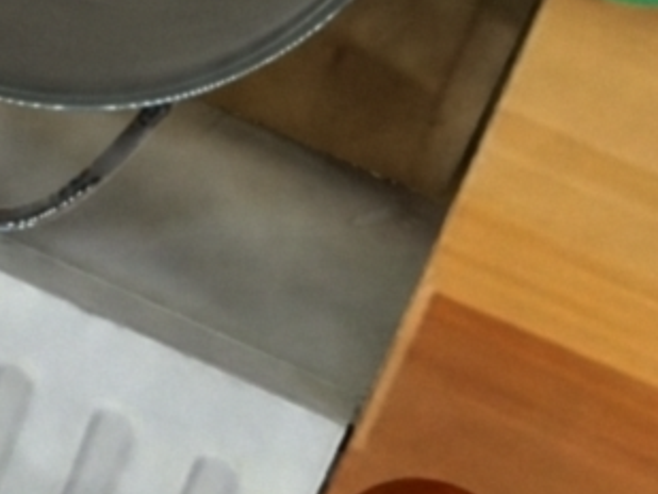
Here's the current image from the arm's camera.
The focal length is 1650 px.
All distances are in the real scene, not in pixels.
| the spot at 67,277 → the spot at 184,220 length | 4.6cm |
| Euclidean distance the spot at 77,237 to the spot at 182,446 | 4.5cm |
| distance camera to the spot at 173,316 | 27.1cm |
| distance from camera to the spot at 67,277 | 26.9cm |
| camera depth of the spot at 173,199 | 31.8cm |
| the spot at 77,237 observed depth | 29.0cm |
| far object the spot at 182,446 vs the spot at 184,220 | the spot at 184,220 |
| the spot at 173,199 to the spot at 173,316 straight line | 5.1cm |
